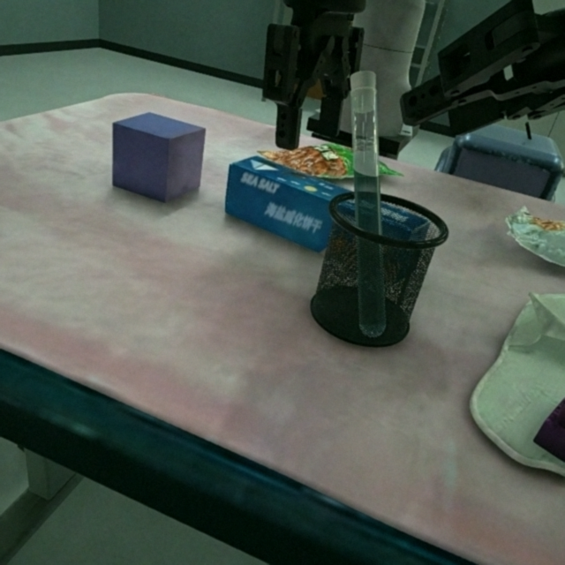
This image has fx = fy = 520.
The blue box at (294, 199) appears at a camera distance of 20 inches.
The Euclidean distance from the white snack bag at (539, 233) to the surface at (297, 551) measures 18 inches.
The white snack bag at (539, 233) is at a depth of 23 inches.
